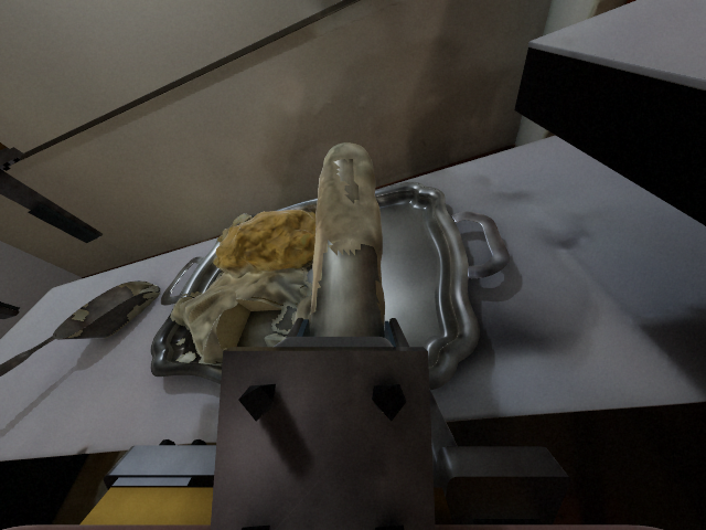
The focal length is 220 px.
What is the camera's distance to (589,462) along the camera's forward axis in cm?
59.5

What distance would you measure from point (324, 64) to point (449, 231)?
1.226 m

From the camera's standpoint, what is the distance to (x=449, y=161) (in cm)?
147.2

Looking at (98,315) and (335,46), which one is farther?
(335,46)

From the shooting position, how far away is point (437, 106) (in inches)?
48.12

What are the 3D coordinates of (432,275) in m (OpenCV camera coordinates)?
(0.106, 0.014, 0.288)

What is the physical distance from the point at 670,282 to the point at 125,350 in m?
0.742

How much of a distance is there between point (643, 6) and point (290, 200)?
5.418 ft

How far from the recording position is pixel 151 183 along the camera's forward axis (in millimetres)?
1446

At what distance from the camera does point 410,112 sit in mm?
1234

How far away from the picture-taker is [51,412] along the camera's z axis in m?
0.349

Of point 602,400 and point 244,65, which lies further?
point 244,65

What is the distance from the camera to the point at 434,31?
0.996 meters

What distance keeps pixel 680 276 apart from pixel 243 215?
2.050 feet

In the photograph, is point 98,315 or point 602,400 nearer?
point 602,400

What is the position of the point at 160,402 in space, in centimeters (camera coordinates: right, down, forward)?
(-26.4, 18.9, 29.9)

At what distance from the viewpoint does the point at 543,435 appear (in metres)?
0.650
